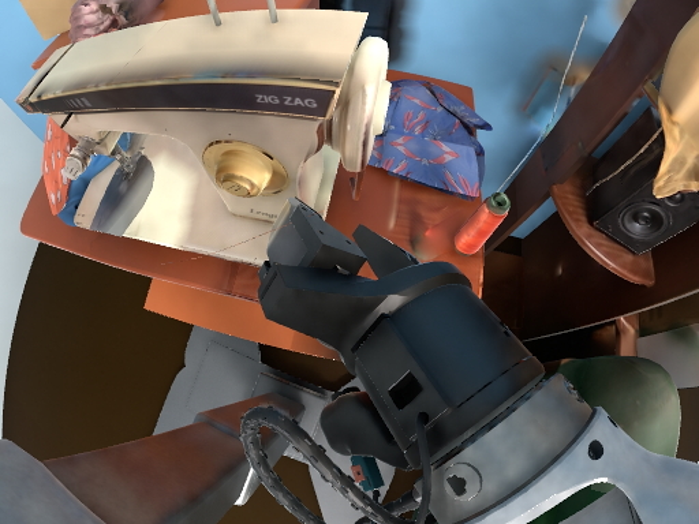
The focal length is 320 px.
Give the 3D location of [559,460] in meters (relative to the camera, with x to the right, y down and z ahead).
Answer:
(0.060, 0.057, 0.064)

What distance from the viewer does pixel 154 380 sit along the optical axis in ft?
3.17

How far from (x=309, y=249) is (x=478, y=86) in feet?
2.23

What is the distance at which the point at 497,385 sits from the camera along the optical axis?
0.298 ft

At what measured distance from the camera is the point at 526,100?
579 millimetres

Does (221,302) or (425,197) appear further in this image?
(221,302)

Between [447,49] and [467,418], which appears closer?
[467,418]

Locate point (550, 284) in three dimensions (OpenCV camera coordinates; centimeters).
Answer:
(66.6, 7.4, 89.8)

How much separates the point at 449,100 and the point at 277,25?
0.39m

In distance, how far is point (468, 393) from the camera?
0.304 ft

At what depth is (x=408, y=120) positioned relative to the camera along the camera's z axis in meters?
0.45

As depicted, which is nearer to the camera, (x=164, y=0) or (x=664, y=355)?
(x=164, y=0)

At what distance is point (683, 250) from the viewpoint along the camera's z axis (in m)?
0.37

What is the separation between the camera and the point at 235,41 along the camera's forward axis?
15.7 centimetres

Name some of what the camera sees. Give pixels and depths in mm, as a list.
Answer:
- blue floral fabric (437,133): 441 mm
- cream sewing machine (184,113): 183 mm
- thread spool (479,232): 324 mm

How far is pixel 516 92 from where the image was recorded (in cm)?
56.8

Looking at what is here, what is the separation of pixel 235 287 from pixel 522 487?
0.36 meters

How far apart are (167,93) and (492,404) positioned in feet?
0.77
